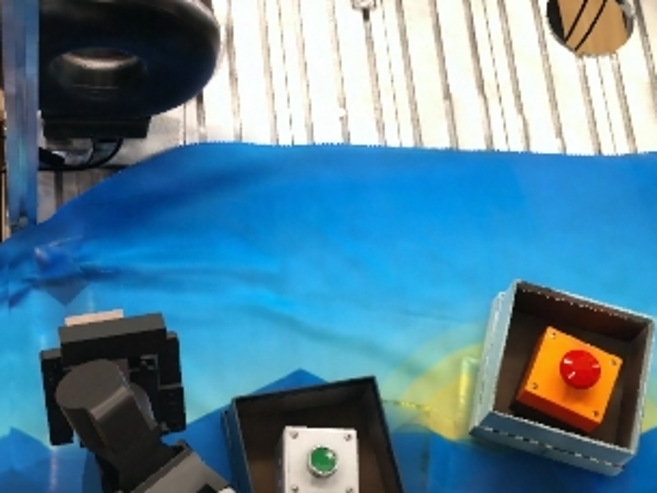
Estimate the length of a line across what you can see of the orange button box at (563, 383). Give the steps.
Actual size ≈ 9.2 cm
Endpoints: (523, 366), (607, 402)
Size in the image = √((607 - 523)² + (402 - 366)²) = 91 px
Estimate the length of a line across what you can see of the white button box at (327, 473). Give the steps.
Actual size ≈ 7.8 cm
Endpoints: (276, 473), (358, 473)
Size in the image = 358 - 276 = 82 px
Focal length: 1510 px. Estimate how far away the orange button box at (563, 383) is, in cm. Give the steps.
Distance from the camera = focal length × actual size / size in the image = 1510 × 9.2 / 91 = 152.7 cm
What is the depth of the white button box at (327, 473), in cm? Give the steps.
Distance from the camera = focal length × actual size / size in the image = 1510 × 7.8 / 82 = 143.6 cm
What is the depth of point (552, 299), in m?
1.54
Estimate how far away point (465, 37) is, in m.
1.74
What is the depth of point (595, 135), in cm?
170.6
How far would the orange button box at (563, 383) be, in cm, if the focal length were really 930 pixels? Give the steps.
Distance from the camera = focal length × actual size / size in the image = 930 × 9.2 / 91 = 94.0 cm
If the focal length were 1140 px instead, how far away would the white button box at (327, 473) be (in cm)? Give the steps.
Distance from the camera = focal length × actual size / size in the image = 1140 × 7.8 / 82 = 108.4 cm
